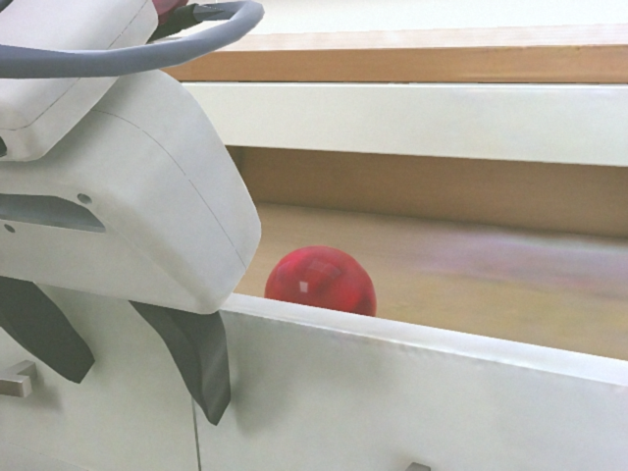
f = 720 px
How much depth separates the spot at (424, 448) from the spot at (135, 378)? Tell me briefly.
It's 7.5 centimetres farther away.
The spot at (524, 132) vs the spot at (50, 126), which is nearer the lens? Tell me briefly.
The spot at (50, 126) is closer.
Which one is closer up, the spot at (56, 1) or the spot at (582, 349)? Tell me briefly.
The spot at (56, 1) is closer.
